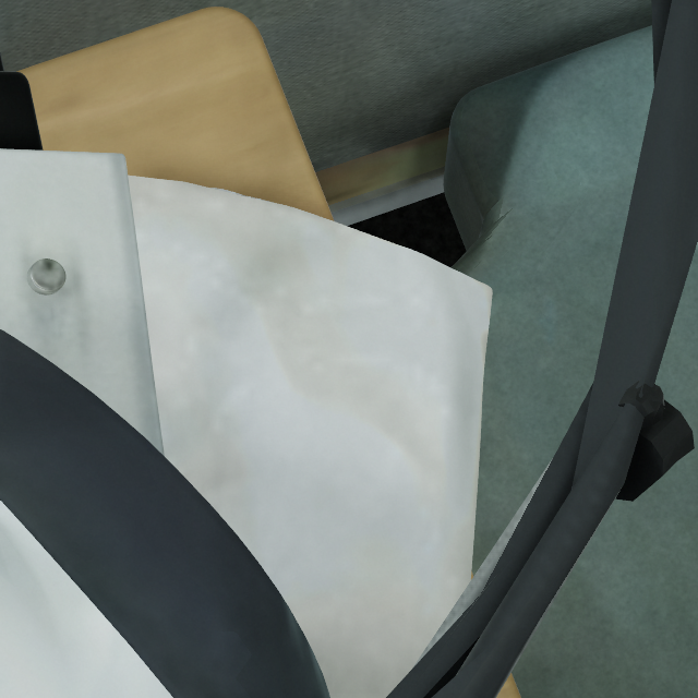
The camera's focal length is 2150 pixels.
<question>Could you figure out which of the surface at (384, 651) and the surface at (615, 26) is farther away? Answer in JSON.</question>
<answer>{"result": "surface at (615, 26)"}</answer>
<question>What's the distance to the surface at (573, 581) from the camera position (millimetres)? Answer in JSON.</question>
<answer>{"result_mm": 928}</answer>
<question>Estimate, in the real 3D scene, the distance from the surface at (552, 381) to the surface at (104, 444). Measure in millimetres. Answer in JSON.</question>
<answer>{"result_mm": 698}</answer>
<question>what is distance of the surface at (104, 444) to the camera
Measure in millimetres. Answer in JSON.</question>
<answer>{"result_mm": 262}</answer>
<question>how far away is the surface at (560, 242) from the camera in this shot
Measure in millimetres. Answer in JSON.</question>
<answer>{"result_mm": 967}</answer>
